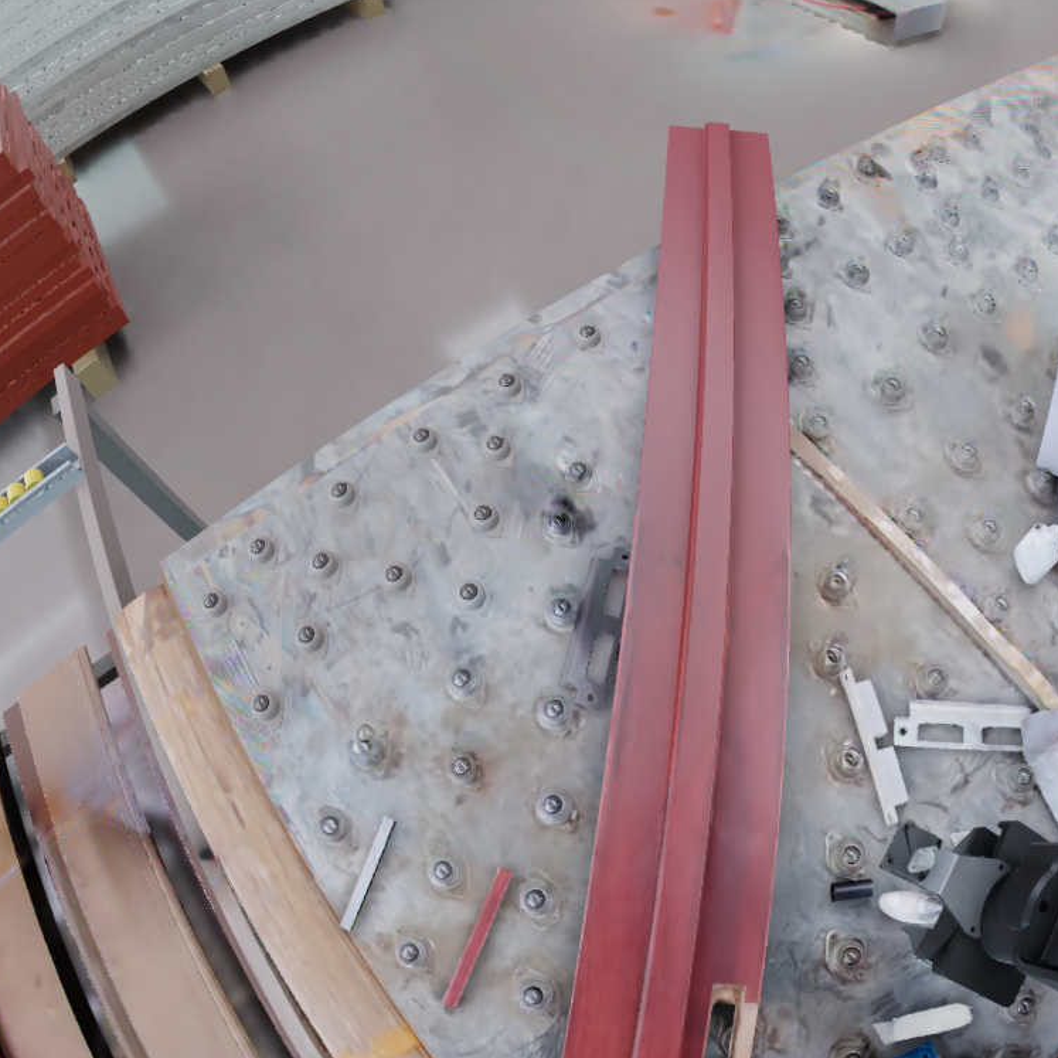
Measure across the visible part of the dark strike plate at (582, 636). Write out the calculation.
True size ≈ 14.2 cm
Edges: (578, 705), (618, 547)
Size in the image = √((618 - 578)² + (705 - 547)²) = 163 px
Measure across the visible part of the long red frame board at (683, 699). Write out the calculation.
True size ≈ 13.0 cm
Edges: (614, 691), (785, 713)
Size in the image = √((785 - 614)² + (713 - 691)²) = 172 px
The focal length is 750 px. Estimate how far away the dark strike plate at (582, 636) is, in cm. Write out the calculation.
Distance = focal length · true size / size in the image = 750 · 14.2 / 163 = 65.3 cm
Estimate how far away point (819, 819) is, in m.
0.53
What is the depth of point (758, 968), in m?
0.45
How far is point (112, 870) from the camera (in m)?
1.13
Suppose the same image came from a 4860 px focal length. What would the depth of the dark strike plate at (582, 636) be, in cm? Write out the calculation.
Distance = focal length · true size / size in the image = 4860 · 14.2 / 163 = 423.4 cm
